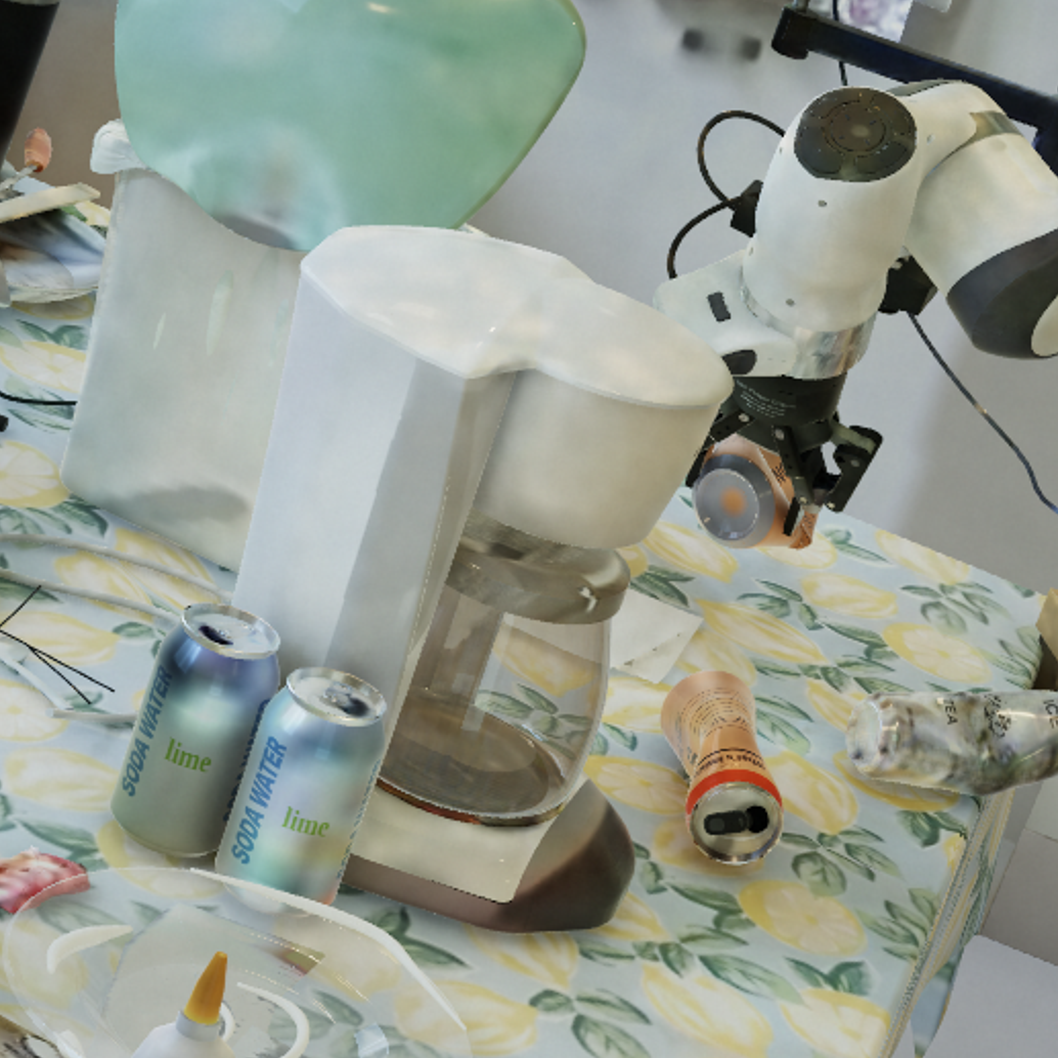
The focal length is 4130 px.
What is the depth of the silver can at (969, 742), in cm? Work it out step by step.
True span ≈ 6.4 cm
Endpoints: (969, 692), (971, 796)
Span in the image = sqrt((971 - 969)^2 + (796 - 692)^2) = 104 px
Depth = focal length * true span / span in the image = 4130 * 6.4 / 104 = 254.2 cm
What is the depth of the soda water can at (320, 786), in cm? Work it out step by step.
True span ≈ 6.5 cm
Endpoints: (247, 762), (367, 801)
Span in the image = sqrt((367 - 247)^2 + (801 - 762)^2) = 126 px
Depth = focal length * true span / span in the image = 4130 * 6.5 / 126 = 213.1 cm
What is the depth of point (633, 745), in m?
2.469
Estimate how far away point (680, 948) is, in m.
2.255
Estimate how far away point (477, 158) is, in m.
2.345
